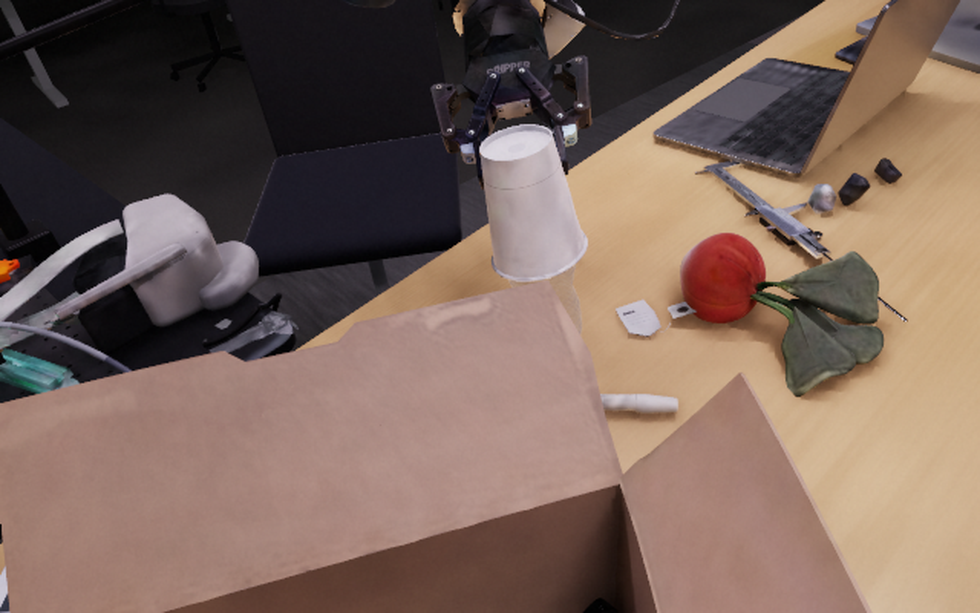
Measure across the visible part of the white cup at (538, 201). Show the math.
Actual size ≈ 7.0 cm
Edges: (487, 207), (570, 198)
Apparent size = √((570 - 487)² + (207 - 198)²) = 83 px
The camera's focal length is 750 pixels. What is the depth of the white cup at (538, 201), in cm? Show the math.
Depth = focal length · actual size / apparent size = 750 · 7.0 / 83 = 63.3 cm
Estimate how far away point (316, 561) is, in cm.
29.0
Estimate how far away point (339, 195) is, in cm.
160.7
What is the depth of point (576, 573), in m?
0.34
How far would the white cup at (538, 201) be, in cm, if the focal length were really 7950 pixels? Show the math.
Depth = focal length · actual size / apparent size = 7950 · 7.0 / 83 = 670.5 cm
